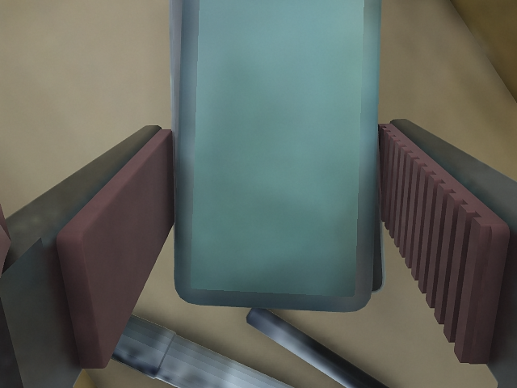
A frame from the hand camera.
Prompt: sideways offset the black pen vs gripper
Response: Right 0.6 centimetres

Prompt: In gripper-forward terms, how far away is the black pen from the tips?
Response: 5.7 centimetres

